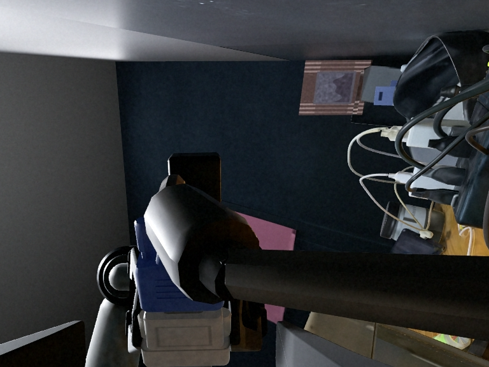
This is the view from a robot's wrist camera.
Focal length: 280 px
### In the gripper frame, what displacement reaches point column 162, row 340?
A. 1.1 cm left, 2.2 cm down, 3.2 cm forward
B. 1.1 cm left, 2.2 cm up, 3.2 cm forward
A

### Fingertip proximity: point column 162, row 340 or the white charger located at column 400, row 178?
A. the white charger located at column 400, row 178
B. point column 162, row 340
B

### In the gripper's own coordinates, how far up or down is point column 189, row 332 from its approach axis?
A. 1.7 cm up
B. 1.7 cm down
B

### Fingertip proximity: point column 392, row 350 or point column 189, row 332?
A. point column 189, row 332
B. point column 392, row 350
A

